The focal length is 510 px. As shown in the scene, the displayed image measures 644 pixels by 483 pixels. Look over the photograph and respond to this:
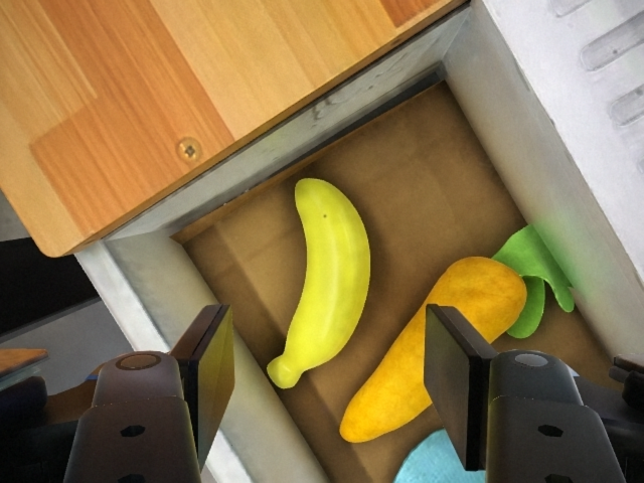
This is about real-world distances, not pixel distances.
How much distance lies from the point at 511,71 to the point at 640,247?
6.6cm

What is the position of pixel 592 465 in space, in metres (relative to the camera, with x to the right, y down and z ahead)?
(0.024, 0.020, 0.046)

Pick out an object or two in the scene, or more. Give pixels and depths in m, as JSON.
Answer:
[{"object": "yellow banana toy", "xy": [331, 328], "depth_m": 0.221}, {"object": "carrot toy", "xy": [503, 287], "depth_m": 0.216}]

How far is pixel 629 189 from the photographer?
154 millimetres

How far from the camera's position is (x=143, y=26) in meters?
0.16

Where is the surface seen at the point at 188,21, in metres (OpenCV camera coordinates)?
(-0.042, -0.069, 0.160)

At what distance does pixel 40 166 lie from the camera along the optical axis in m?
0.17

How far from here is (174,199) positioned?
18.6 cm

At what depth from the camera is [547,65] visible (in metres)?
0.15

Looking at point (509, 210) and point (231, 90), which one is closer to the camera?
point (231, 90)

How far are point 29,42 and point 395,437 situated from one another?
225 millimetres

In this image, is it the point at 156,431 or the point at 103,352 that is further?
the point at 103,352

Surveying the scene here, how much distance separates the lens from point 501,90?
0.610 ft

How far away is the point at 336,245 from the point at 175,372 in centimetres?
14.6

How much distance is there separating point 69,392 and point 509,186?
0.727ft

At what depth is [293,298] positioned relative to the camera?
25.0 centimetres

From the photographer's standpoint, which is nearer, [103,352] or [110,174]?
[110,174]

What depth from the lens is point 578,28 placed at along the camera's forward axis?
0.15m
